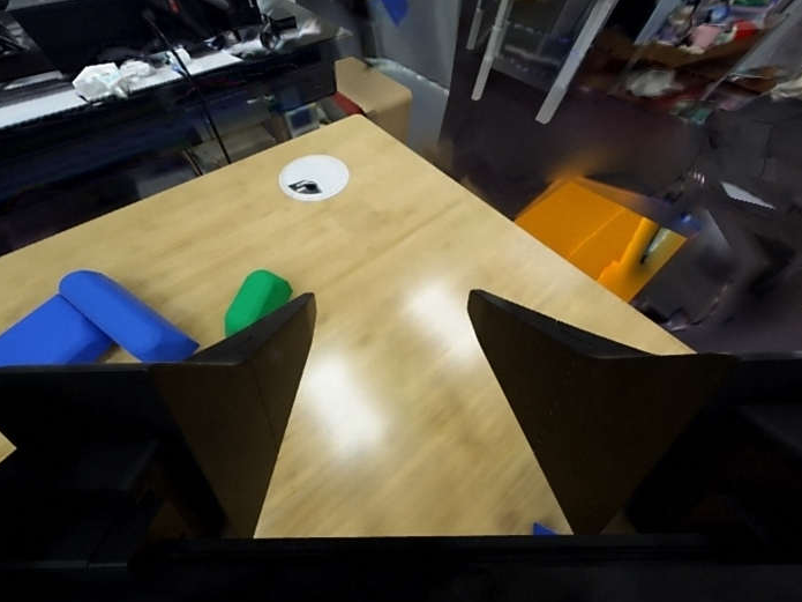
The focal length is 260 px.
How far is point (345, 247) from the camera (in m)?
0.29
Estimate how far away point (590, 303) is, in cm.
25.0
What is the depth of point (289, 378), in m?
0.08
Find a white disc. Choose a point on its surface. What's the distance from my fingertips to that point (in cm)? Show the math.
Where the fingertips would meet: at (392, 303), depth ≈ 11.0 cm
White disc: at (308, 168), depth ≈ 35.4 cm
Forward = object depth − fingertip depth = 35.4 − 11.0 = 24.4 cm
Right of the fingertips ≈ -9.1 cm
Down from the fingertips ≈ -16.9 cm
Distance = √(forward² + right² + down²) = √(24.4² + (-9.1)² + (-16.9)²) = 31.0 cm
